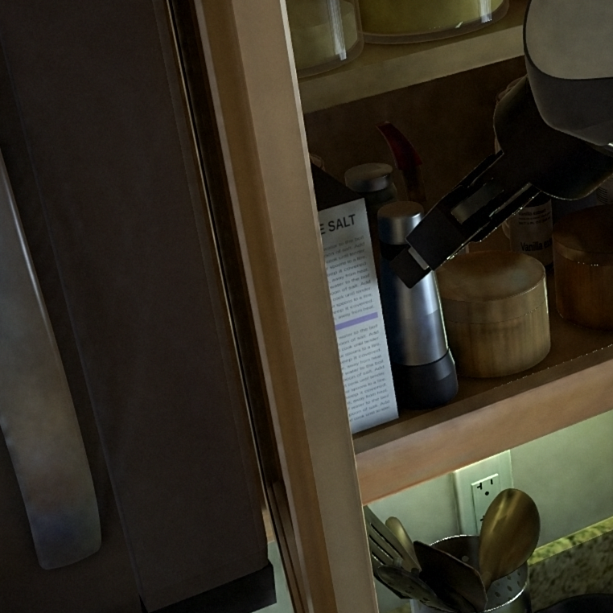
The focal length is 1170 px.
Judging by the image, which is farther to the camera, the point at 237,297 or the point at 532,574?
the point at 532,574

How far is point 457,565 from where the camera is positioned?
1033 mm

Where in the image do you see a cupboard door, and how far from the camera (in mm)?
(318, 535), 338 mm

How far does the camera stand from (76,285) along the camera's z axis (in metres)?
0.542

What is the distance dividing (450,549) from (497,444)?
43.5 centimetres

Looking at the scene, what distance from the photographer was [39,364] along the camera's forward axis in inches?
19.64

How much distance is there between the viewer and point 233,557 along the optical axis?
63.3 cm

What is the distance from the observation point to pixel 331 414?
321 millimetres

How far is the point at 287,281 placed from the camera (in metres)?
0.303

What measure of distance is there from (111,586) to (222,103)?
0.383m

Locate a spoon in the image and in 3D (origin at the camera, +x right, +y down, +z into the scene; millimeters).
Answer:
(496, 557), at (193, 255, 1186)

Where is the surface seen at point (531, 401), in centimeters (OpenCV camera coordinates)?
(15.6, 6.6, 81.2)

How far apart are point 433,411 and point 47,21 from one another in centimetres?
41.3

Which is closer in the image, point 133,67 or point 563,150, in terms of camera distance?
point 133,67

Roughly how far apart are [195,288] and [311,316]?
0.868 feet

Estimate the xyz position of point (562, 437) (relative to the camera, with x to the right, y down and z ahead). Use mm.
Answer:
(276, 141, 1259)

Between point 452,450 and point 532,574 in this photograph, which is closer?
point 452,450

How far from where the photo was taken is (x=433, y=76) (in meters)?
0.729

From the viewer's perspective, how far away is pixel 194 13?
0.562 m
